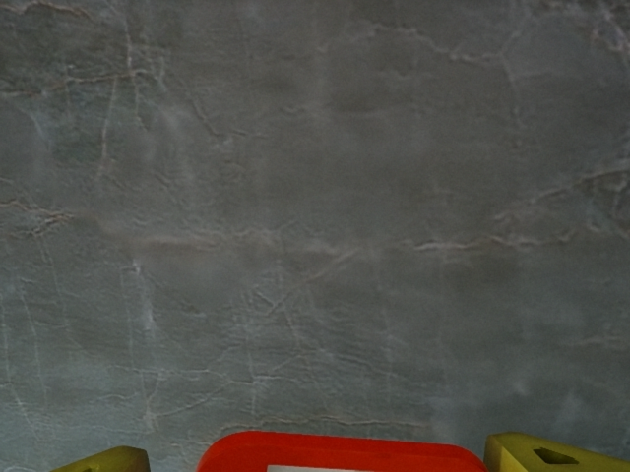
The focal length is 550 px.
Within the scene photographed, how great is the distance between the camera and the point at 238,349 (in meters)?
0.147

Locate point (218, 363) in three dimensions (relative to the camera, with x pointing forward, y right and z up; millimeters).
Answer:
(149, -26, -34)

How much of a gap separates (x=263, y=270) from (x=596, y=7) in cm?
9.3

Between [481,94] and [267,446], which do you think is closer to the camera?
[267,446]

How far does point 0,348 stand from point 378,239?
114 mm

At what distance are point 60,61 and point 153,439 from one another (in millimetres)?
105

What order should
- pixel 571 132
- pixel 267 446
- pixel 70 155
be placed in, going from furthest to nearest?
pixel 70 155 → pixel 571 132 → pixel 267 446

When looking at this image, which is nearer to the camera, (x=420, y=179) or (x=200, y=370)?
(x=420, y=179)

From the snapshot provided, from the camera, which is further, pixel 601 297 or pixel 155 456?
pixel 155 456

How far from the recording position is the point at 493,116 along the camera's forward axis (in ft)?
0.397

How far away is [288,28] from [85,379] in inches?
4.37

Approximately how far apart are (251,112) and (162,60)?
0.080ft

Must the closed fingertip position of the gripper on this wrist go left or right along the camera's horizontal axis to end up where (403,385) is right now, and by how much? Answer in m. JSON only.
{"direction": "right", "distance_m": 0.021}

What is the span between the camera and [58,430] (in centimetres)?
16.4

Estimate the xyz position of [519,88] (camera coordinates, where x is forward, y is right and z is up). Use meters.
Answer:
(0.119, 0.044, 0.032)

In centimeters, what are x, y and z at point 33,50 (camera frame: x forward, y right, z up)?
(13.5, -6.9, 4.5)

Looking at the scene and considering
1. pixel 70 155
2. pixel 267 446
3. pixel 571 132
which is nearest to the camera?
pixel 267 446

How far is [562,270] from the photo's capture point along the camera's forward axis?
0.127 meters

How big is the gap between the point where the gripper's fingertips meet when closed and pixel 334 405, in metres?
0.056

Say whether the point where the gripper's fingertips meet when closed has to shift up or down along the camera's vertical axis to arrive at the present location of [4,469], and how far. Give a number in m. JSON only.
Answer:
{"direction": "down", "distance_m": 0.036}

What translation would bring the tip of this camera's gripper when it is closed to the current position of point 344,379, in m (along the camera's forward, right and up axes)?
(0.053, 0.007, 0.000)

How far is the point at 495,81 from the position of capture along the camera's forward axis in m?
0.119

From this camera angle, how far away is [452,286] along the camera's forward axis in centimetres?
13.2

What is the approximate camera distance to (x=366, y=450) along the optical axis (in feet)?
0.268

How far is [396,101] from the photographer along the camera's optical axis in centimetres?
12.4

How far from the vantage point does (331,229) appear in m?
0.134
